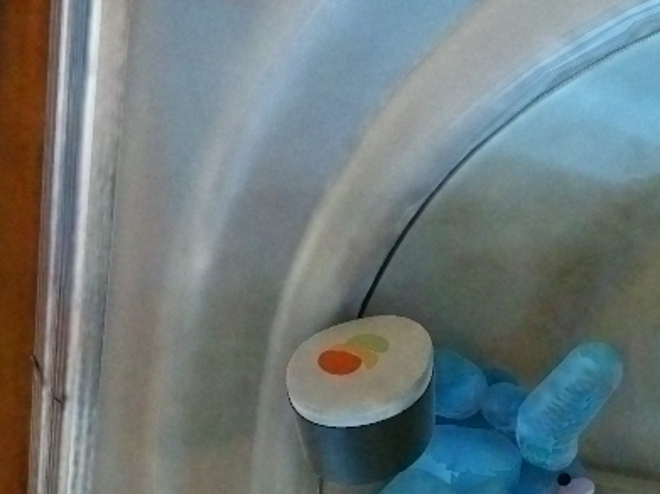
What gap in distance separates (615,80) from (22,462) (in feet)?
0.757

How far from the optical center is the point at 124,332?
186 mm

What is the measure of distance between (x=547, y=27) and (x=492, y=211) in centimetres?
6.0

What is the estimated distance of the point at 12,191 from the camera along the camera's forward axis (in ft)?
0.707

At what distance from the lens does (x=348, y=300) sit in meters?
0.163

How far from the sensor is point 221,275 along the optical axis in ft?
0.526

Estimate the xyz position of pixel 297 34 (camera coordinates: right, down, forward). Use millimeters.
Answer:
(-5, -37, 122)

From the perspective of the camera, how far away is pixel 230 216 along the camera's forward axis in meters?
0.151

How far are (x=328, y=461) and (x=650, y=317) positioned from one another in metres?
0.113

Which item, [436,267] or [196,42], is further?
[436,267]

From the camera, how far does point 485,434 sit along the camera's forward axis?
0.609ft

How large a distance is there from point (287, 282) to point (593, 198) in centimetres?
8.5

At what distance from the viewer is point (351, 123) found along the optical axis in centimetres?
14.3

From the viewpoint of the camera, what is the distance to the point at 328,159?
5.87 inches

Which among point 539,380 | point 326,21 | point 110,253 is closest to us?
point 326,21

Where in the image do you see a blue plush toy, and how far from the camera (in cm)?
(461, 454), 17.6 cm

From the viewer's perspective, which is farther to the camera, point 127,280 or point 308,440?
point 127,280

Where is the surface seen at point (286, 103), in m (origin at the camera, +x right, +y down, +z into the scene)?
(-0.008, -0.028, 0.134)
